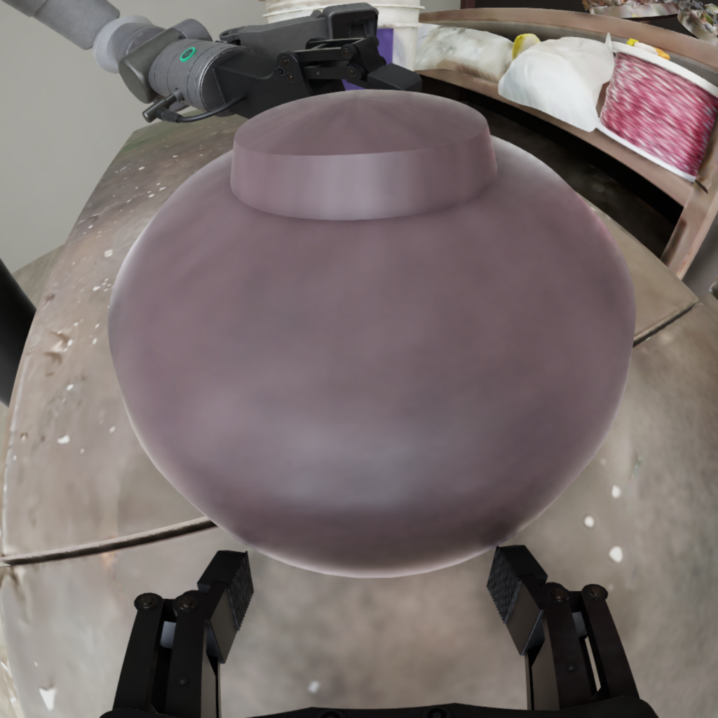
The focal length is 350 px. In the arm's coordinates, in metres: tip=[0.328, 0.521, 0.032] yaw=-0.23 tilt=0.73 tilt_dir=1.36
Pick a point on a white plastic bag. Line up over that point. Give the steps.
White plastic bag: pixel (548, 71)
Where the gripper would land: (371, 573)
Error right in the image ≈ 0.153 m
Error up in the image ≈ 0.302 m
Image right, in the arm's axes = (cos(yaw), sin(yaw)) = (cos(-0.23), sin(-0.23)) = (0.974, -0.228)
Image up, in the arm's axes = (-sin(yaw), cos(yaw)) = (0.228, 0.974)
Move = error right × image right + error up × image up = 0.153 × (0.974, -0.228) + 0.302 × (0.228, 0.974) = (0.218, 0.259) m
Goal = tip + move = (0.328, 0.521) + (0.218, 0.259) = (0.546, 0.780) m
Length of the move = √(0.218² + 0.259²) = 0.339 m
Already lined up (within 0.02 m)? 0.339 ≥ 0.02, so no
